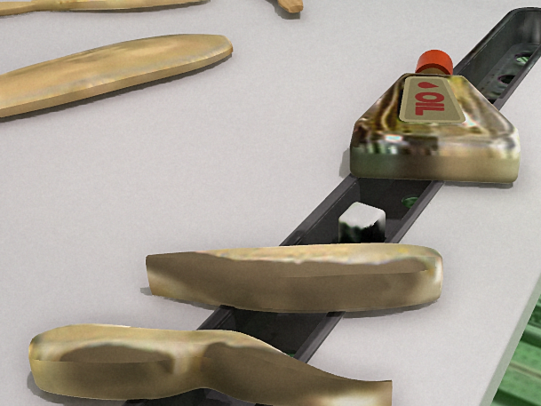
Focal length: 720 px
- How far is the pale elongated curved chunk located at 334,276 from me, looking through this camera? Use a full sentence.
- Measured from the camera, the pale elongated curved chunk located at 334,276 is 13.8 cm away.
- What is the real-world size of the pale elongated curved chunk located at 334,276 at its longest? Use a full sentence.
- Tip to tip, the pale elongated curved chunk located at 334,276 measures about 5.9 cm.
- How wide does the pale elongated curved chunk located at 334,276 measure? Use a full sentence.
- The breadth of the pale elongated curved chunk located at 334,276 is about 1.3 cm.
